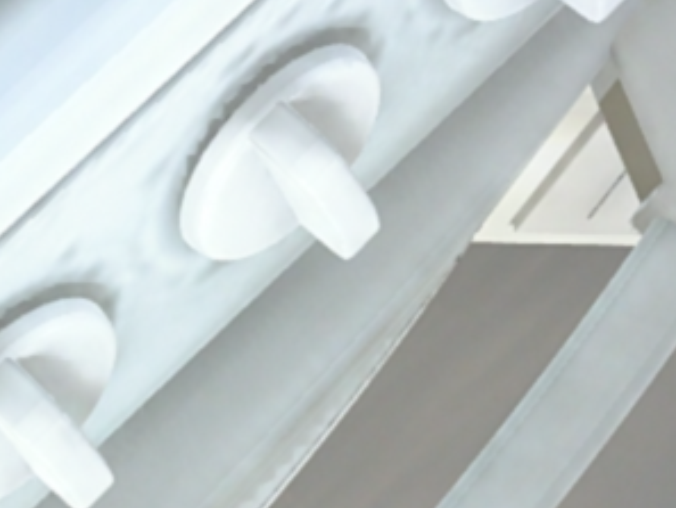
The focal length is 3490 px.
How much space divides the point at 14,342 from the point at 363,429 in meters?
0.887

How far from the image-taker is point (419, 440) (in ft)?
4.972

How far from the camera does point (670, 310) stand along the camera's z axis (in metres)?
0.753

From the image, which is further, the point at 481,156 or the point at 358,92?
the point at 481,156

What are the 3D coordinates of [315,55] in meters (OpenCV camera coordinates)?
(-0.004, -0.037, 0.651)

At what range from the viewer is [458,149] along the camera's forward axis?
0.746m

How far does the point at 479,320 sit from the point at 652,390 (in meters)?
0.082

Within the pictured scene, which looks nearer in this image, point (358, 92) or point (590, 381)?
point (358, 92)

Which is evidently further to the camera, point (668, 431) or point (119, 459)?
point (668, 431)

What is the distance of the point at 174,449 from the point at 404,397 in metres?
0.793

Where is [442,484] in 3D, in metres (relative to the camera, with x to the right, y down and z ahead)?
(0.045, 0.100, 1.513)

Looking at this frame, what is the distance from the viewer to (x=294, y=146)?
2.105 ft

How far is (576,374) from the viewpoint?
0.748m

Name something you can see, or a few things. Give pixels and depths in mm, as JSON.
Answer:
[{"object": "stove knob", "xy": [269, 194], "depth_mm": 663}]

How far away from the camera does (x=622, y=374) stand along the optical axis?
2.457ft

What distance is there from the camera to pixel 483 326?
152.7 centimetres

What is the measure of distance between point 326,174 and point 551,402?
12.3 cm

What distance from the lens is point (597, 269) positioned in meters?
1.537
